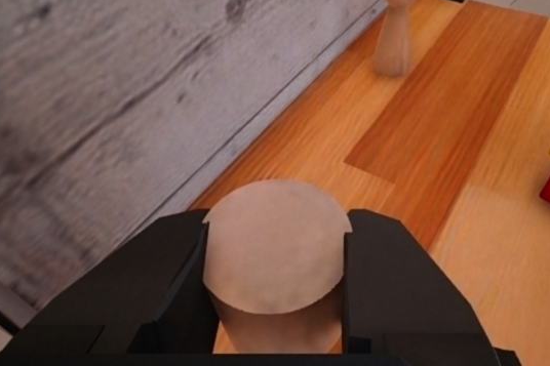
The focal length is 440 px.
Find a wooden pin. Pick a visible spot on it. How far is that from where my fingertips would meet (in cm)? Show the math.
Where the fingertips would meet: at (282, 252), depth ≈ 9.3 cm
Wooden pin: at (393, 66), depth ≈ 26.8 cm
Forward = object depth - fingertip depth = 26.8 - 9.3 = 17.5 cm
Right of the fingertips ≈ 5.2 cm
Down from the fingertips ≈ -8.6 cm
Distance = sqrt(forward^2 + right^2 + down^2) = sqrt(17.5^2 + 5.2^2 + (-8.6)^2) = 20.2 cm
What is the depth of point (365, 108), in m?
0.256
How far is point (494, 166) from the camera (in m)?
0.225
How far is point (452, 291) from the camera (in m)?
0.063
